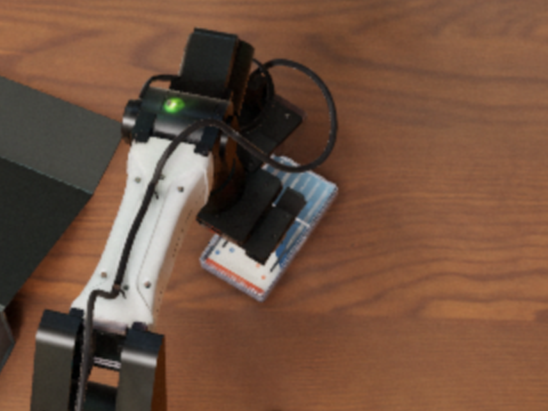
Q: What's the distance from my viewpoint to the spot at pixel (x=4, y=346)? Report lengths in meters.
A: Roughly 1.96 m
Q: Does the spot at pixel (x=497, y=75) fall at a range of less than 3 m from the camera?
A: Yes
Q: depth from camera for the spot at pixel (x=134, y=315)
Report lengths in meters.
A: Roughly 1.56 m
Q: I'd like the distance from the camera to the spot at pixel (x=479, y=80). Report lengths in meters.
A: Roughly 2.07 m
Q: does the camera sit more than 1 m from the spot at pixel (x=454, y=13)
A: Yes
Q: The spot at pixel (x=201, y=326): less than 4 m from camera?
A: Yes
